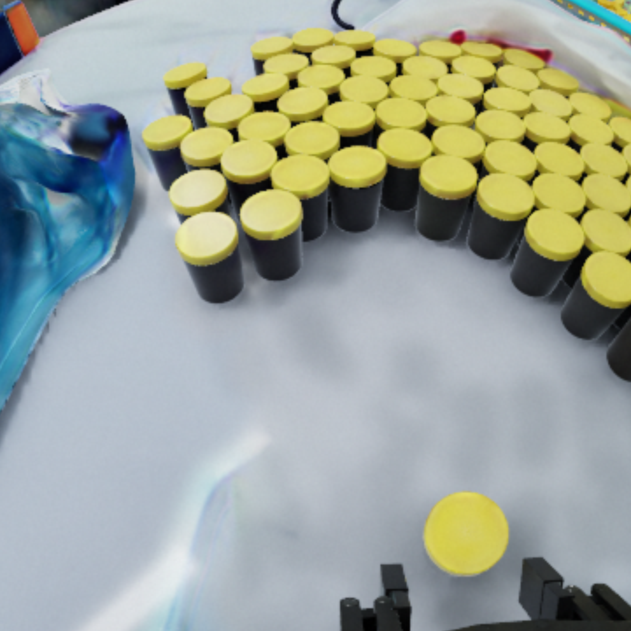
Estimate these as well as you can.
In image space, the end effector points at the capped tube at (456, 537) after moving up.
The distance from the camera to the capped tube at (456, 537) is 8 in.
